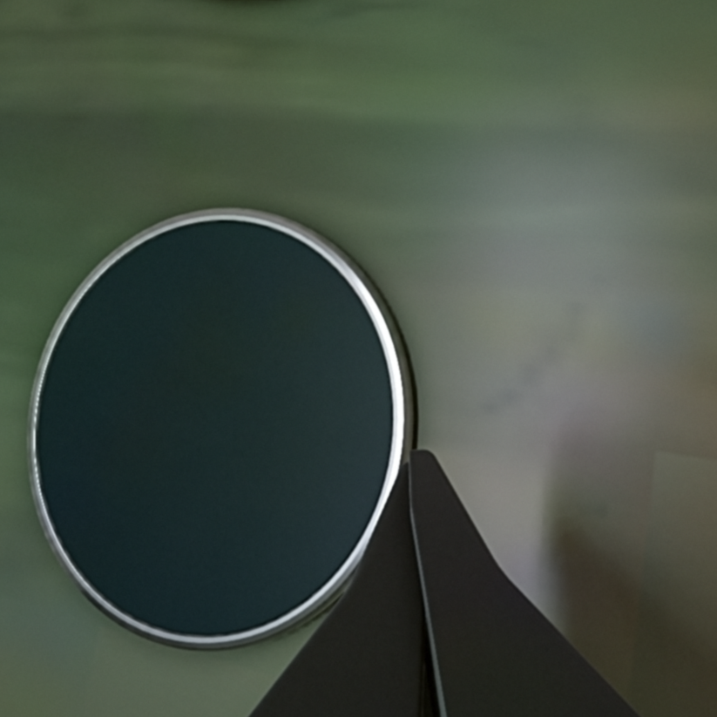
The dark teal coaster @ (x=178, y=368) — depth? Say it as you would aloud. two hundred millimetres
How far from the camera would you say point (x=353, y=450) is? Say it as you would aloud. one hundred eighty millimetres
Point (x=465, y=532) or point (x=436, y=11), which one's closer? point (x=465, y=532)
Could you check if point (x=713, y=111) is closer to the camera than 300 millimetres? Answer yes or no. yes
